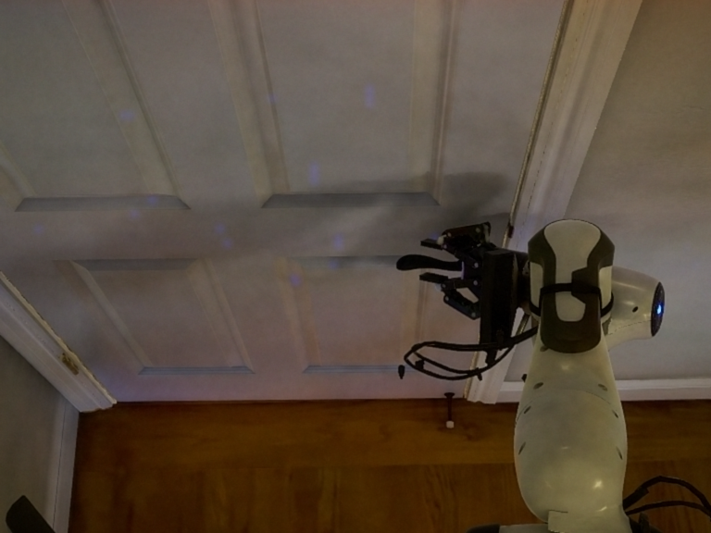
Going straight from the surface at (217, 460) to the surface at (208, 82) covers 1.35 m.
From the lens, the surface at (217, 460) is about 2.33 m away.
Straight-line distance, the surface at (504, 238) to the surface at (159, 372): 0.94 m.
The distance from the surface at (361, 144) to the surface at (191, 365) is 0.97 m.
